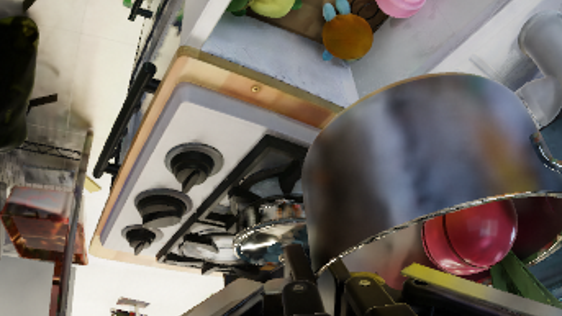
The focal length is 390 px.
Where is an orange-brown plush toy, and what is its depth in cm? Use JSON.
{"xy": [356, 41], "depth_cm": 30.2}
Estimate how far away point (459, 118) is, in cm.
11.9
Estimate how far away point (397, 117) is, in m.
0.13
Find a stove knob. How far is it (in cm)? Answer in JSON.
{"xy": [154, 208], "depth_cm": 36.2}
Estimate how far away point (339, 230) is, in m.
0.14
